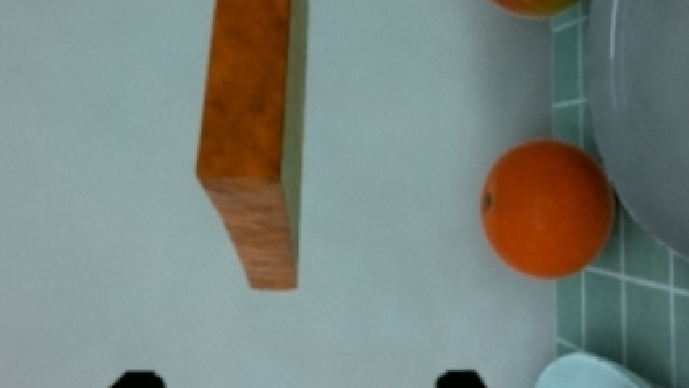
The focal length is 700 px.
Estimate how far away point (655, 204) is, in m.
0.312
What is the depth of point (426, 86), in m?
0.430
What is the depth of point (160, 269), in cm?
38.9
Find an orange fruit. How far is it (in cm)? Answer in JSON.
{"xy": [536, 189], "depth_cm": 34.2}
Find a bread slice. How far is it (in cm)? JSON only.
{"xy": [262, 92], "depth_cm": 12.8}
